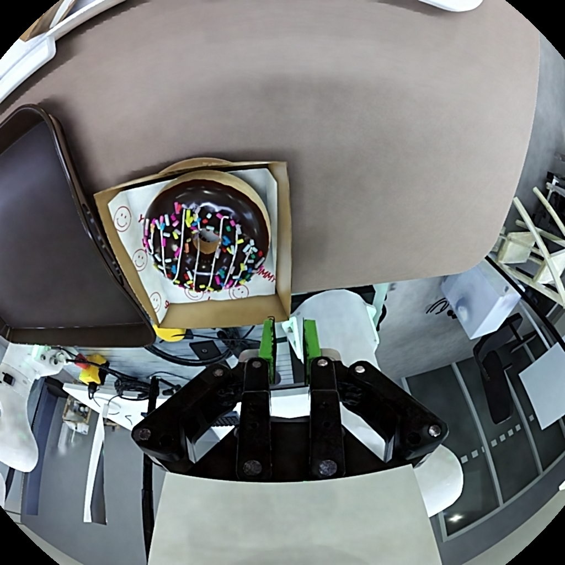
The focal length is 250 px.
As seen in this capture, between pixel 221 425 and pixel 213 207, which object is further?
pixel 221 425

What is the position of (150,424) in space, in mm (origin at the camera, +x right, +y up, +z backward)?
(-55, -59, -81)

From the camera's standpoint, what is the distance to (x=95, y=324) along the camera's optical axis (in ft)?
0.84

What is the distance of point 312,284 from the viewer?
0.804ft

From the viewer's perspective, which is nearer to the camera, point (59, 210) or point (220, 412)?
point (220, 412)

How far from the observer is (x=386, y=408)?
0.09 m

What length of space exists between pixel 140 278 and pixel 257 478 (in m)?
0.18

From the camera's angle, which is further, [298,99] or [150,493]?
[150,493]

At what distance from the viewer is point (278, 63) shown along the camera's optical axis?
11.2 centimetres

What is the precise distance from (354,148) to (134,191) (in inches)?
6.49

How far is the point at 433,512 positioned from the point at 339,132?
41.5cm

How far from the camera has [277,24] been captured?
9.1cm

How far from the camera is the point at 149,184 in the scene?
6.16 inches

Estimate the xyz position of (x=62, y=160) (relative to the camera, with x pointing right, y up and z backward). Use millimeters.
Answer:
(-148, 82, -105)

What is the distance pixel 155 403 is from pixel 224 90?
549 mm

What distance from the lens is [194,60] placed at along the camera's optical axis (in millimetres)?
103

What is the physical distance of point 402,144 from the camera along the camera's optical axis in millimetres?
152

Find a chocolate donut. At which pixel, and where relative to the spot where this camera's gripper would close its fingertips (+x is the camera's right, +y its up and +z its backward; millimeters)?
[233, 211], offset (-34, 77, 19)
